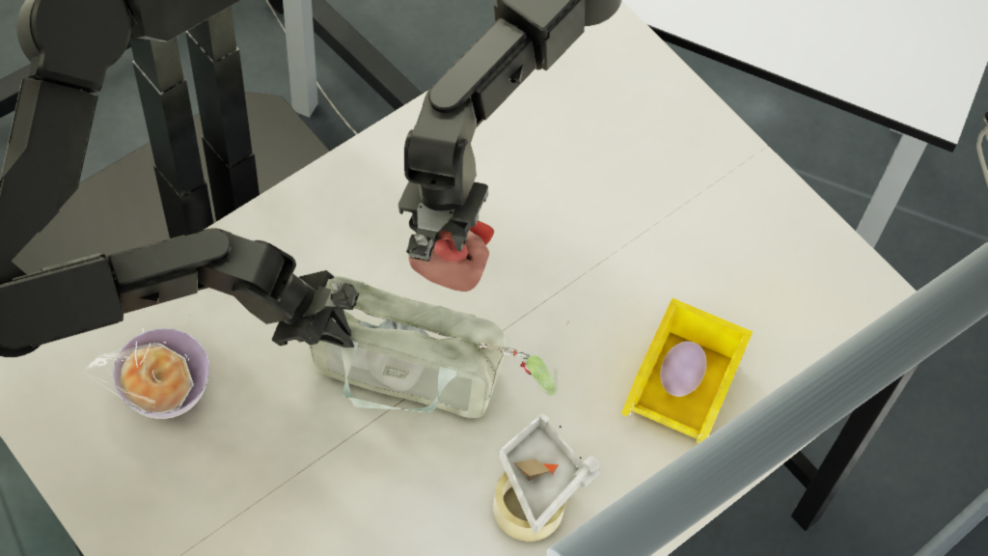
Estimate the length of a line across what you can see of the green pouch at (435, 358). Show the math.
Actual span ≈ 14.8 cm
Edges: (420, 411), (450, 309)
Apparent span = √((450 − 420)² + (411 − 309)²) = 106 px
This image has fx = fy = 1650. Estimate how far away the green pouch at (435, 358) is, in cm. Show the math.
Distance from the camera = focal length × actual span / apparent span = 1650 × 14.8 / 106 = 230.4 cm
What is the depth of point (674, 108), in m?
2.604
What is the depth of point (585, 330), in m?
2.404
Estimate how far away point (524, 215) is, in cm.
249.3
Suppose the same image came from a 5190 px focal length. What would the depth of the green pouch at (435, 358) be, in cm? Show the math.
Distance from the camera = focal length × actual span / apparent span = 5190 × 14.8 / 106 = 724.6 cm
